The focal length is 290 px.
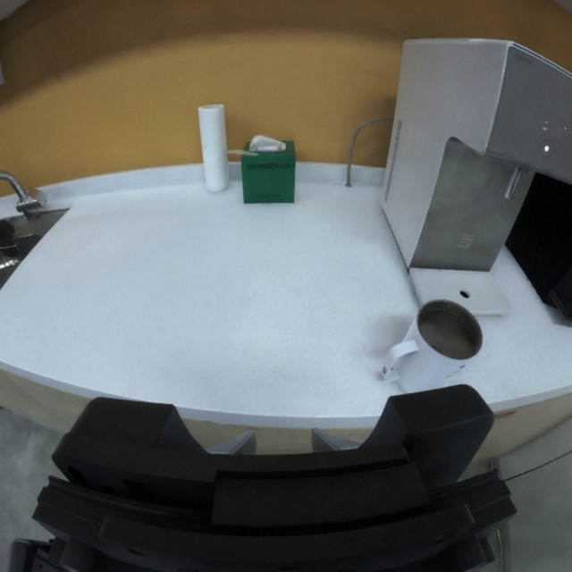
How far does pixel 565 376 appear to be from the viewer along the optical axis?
30.9 centimetres

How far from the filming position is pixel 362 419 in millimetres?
315

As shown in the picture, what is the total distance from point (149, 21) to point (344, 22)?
1.499 feet

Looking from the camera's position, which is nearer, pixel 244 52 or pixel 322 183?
pixel 244 52

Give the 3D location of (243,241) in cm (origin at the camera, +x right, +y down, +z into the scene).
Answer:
(-8.0, -8.3, 54.0)

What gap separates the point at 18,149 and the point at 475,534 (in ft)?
4.069

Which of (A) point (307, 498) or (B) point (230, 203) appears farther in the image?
(B) point (230, 203)

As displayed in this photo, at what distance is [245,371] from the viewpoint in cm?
35.0

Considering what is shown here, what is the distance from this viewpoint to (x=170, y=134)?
658 mm

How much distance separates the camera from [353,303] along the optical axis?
0.431m

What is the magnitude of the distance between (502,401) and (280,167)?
589mm

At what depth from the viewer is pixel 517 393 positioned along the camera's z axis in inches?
12.00

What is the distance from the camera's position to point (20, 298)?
427 millimetres

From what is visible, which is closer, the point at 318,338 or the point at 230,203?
the point at 318,338

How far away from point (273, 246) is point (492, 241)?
396 mm

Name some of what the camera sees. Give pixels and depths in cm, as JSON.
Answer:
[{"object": "white mug", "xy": [412, 363], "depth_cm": 29.4}, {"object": "white paper towel roll", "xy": [213, 123], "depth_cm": 56.4}, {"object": "faucet", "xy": [31, 209], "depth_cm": 65.0}, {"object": "green tissue box", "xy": [275, 164], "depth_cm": 57.8}]

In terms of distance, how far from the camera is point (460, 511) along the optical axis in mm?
25

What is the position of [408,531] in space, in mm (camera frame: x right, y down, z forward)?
(15, 29, 24)
